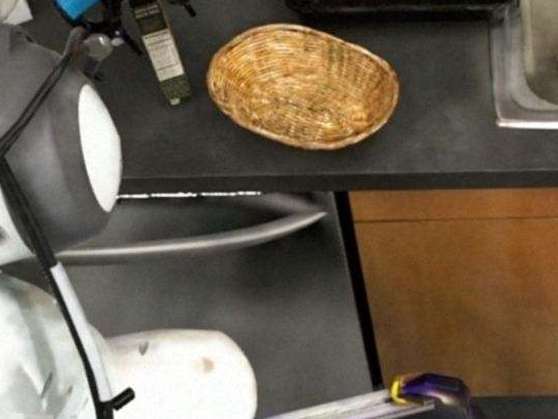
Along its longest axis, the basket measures 0.23 meters.
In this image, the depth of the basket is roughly 1.26 meters.
